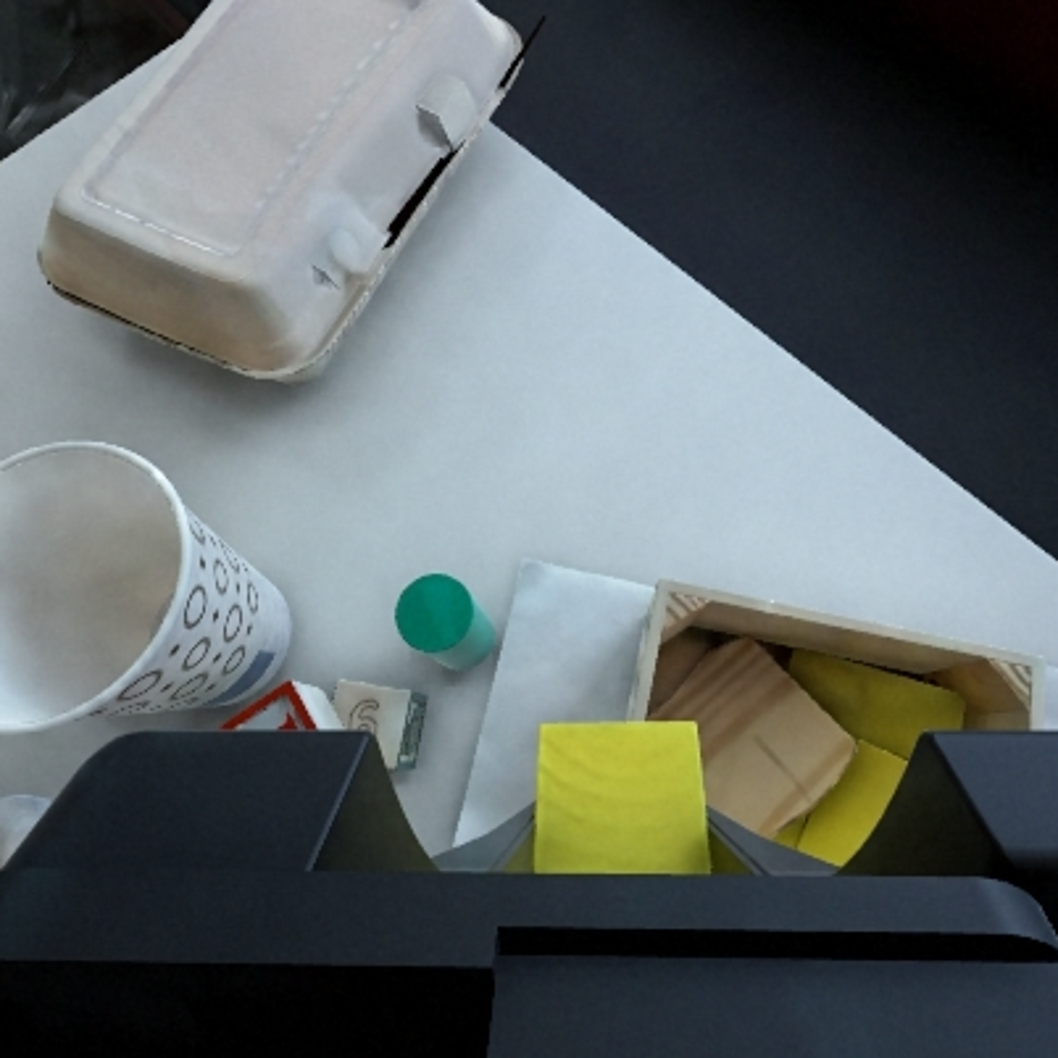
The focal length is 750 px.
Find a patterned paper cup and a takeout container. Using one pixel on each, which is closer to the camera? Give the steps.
Patterned paper cup: pixel (56, 646), depth ≈ 27.3 cm
Takeout container: pixel (335, 59), depth ≈ 34.0 cm
Compare the depths: 27.3 < 34.0
Answer: patterned paper cup
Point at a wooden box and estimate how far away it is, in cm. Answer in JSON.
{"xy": [677, 651], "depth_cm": 31.1}
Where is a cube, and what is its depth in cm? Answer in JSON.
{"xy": [351, 698], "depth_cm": 28.9}
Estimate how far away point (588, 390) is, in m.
0.362
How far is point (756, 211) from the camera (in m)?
0.705
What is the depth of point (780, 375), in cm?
36.0
